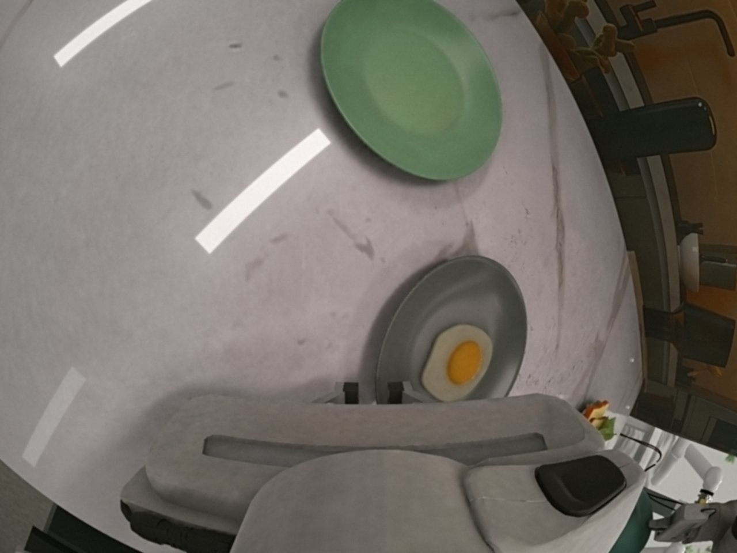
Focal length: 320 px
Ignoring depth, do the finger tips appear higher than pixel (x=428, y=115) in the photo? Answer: no
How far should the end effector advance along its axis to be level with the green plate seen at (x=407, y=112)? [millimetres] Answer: 50 millimetres
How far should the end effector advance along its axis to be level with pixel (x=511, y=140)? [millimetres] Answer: 118 millimetres
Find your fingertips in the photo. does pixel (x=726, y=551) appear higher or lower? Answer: lower
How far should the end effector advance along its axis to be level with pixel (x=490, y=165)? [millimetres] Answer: 101 millimetres
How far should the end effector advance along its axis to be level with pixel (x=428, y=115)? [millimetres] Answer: 59 millimetres
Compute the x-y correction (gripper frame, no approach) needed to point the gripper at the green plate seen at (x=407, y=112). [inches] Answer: 1.1 inches to the right, 7.9 inches up
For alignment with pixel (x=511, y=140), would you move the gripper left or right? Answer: right
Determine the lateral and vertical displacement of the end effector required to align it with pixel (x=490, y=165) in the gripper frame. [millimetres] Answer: 115 millimetres to the right, 173 millimetres up
